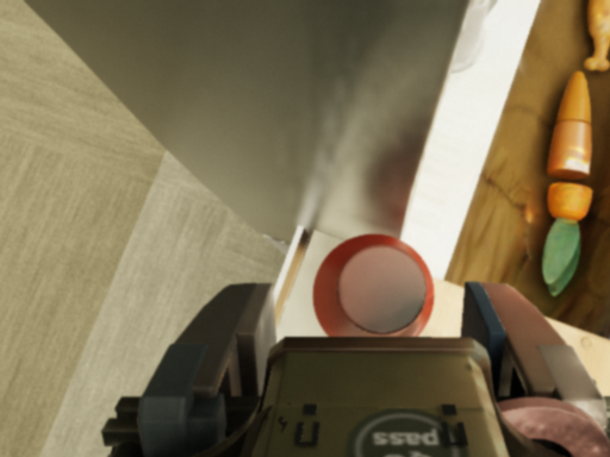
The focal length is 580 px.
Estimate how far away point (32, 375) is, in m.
0.907
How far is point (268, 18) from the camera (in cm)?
6.5
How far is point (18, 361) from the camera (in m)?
0.910
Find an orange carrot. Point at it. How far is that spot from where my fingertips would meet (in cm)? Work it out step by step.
Where the fingertips would meet: at (368, 322), depth ≈ 15.2 cm
Orange carrot: at (559, 240), depth ≈ 48.1 cm
Forward = object depth − fingertip depth = 48.1 − 15.2 = 32.9 cm
Right of the fingertips ≈ 16.5 cm
Down from the fingertips ≈ -2.0 cm
Distance = √(forward² + right² + down²) = √(32.9² + 16.5² + (-2.0)²) = 36.9 cm
